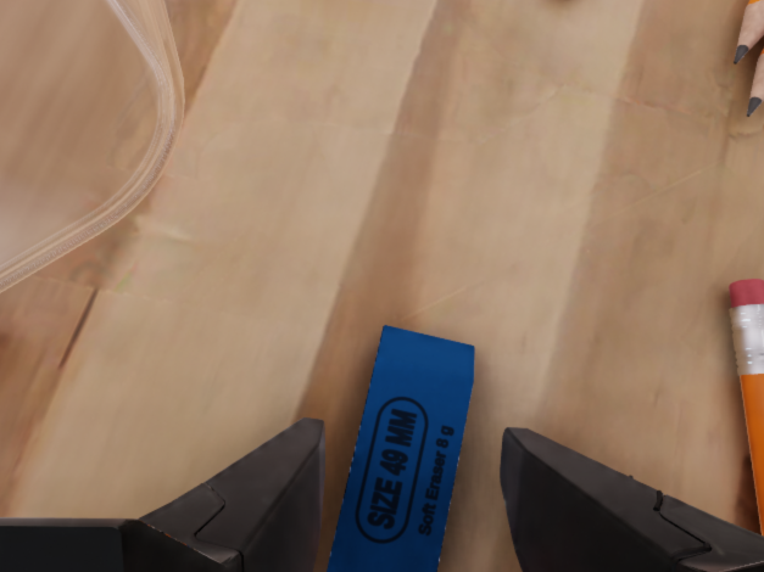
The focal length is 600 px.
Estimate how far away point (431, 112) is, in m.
0.135
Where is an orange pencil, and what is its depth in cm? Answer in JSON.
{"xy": [756, 335], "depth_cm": 12.0}
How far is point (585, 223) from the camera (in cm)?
13.1
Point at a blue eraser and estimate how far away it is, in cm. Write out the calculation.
Position in the image: (405, 425)
Edge pixels: (353, 455), (454, 478)
Size in the image = sqrt((454 - 353)**2 + (478 - 455)**2) = 104 px
Physical size ~ 1.9 cm
Depth = focal length * physical size / size in the image = 600 * 1.9 / 104 = 11.0 cm
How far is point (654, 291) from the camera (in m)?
0.128
